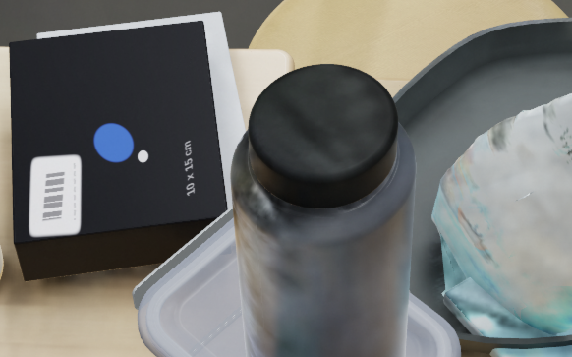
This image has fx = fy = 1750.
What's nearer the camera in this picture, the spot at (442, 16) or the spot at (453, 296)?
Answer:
spot at (453, 296)
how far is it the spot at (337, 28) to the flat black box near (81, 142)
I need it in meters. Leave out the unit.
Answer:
0.4
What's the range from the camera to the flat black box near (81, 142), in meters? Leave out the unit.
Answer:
1.0
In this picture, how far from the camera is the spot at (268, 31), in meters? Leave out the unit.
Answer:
1.4
